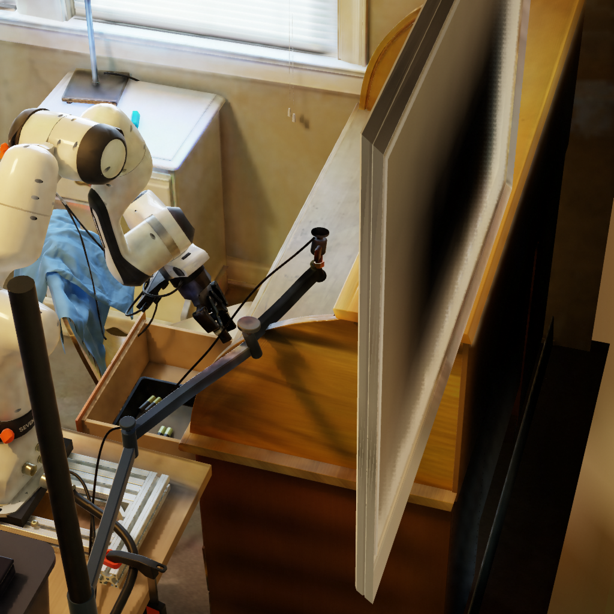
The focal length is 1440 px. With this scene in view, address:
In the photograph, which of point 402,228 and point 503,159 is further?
point 503,159

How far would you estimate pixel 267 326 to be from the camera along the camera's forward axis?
2.613 metres

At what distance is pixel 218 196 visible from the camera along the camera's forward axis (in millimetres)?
4088

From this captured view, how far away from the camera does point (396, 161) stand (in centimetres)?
153.2

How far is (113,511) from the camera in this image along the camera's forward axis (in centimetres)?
234.6

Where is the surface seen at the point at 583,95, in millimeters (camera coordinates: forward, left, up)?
(3593, -690, 528)

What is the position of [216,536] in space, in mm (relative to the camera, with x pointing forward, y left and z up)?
(3023, 190, -483)

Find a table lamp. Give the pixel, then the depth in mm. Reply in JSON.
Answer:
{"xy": [101, 89], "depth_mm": 3909}

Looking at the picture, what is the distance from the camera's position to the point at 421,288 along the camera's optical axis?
1860 millimetres

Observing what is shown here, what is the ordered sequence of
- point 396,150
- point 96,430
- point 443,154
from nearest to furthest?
point 396,150
point 443,154
point 96,430

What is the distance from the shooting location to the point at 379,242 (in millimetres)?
1494

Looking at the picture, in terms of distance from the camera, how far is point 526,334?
3603mm

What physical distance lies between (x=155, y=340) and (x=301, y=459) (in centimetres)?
56.9

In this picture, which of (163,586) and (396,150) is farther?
(163,586)

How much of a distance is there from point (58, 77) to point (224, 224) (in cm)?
63.0

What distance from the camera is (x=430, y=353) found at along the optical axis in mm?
2042

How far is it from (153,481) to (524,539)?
130.7 centimetres

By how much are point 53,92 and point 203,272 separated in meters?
1.221
